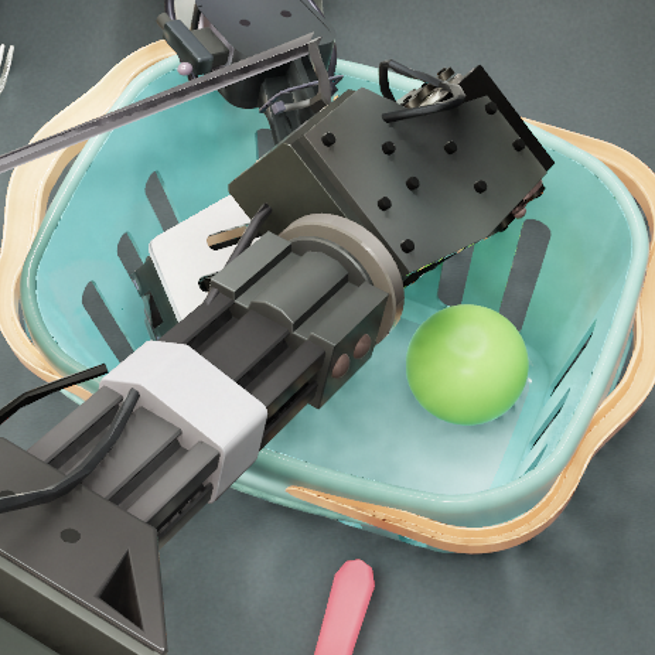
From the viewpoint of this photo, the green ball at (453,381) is 31.4 inches away.
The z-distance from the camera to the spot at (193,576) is 31.6 inches.
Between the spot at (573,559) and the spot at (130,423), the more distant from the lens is the spot at (573,559).
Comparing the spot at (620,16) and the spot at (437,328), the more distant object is the spot at (620,16).
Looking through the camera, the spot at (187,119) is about 31.9 inches away.
